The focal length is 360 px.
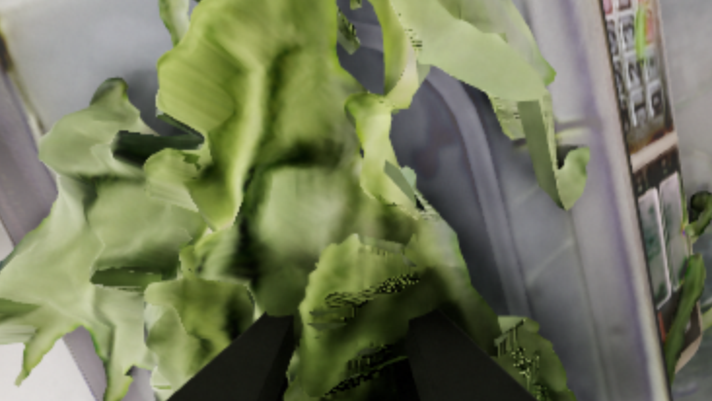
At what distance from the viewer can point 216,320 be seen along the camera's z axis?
4.18 inches

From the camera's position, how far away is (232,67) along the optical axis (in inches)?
3.06

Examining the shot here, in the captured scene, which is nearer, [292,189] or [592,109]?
[292,189]

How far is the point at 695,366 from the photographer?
285 millimetres

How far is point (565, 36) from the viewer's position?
0.424 feet

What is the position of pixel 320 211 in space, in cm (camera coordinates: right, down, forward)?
(-0.8, 0.2, 8.1)

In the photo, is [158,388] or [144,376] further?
[144,376]

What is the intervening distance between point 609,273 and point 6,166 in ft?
0.826

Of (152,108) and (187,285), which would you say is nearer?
(187,285)

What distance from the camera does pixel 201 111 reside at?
3.23 inches

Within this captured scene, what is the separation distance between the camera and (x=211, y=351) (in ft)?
0.371

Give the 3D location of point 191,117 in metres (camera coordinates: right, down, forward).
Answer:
(-0.037, -0.019, 0.082)

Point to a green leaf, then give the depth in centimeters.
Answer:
[697, 265], 23.2 centimeters

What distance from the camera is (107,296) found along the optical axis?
0.442ft

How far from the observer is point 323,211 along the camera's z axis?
0.266ft

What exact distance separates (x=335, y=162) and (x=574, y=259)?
0.126 m

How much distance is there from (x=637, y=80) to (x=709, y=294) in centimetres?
19.8
